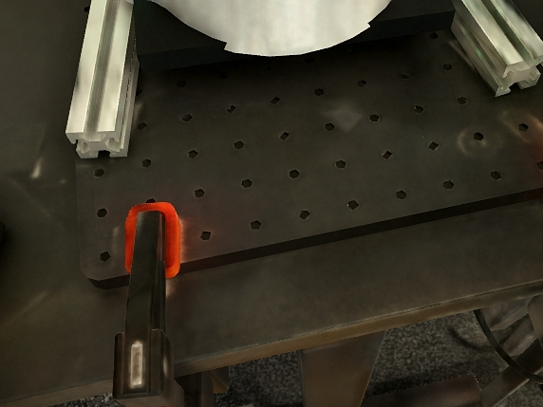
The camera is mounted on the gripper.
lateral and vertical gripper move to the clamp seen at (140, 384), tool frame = 6.0cm left and 8.2cm down
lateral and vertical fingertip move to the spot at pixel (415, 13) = 6.5cm right and 3.9cm up
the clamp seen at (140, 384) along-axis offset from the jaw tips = 9.8cm
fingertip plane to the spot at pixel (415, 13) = 25.0cm
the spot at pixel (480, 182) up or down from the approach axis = down
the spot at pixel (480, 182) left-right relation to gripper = right
